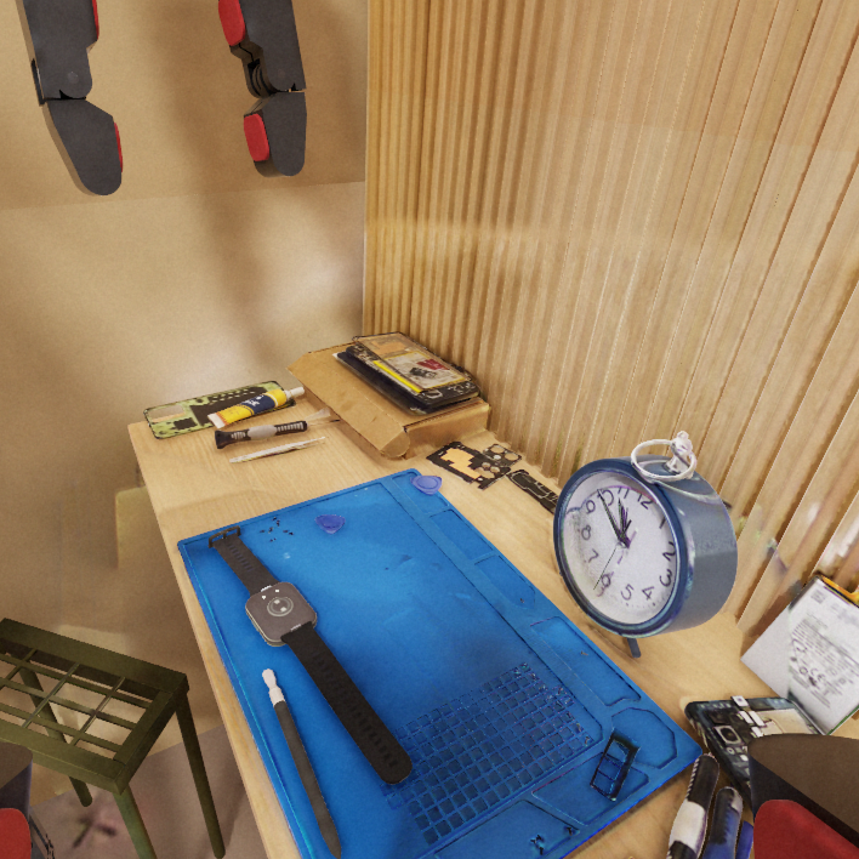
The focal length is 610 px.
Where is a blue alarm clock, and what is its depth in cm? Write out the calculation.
Location: (676, 570)
Opposite edges: (600, 458), (687, 628)
Span in the image = √((687 - 600)² + (628 - 458)²) = 191 px
Physical span ≈ 11.5 cm
Depth = focal length × physical span / span in the image = 610 × 11.5 / 191 = 36.7 cm
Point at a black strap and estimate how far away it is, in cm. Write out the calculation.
Location: (328, 675)
Opposite edges: (293, 626), (403, 779)
Span in the image = √((403 - 293)² + (779 - 626)²) = 188 px
Physical span ≈ 11.9 cm
Depth = focal length × physical span / span in the image = 610 × 11.9 / 188 = 38.6 cm
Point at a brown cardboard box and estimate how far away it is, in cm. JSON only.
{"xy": [460, 419], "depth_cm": 61.4}
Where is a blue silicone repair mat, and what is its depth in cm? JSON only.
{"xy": [397, 596], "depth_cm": 44.7}
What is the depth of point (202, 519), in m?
0.52
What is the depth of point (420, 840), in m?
0.31
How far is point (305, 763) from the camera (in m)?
0.33
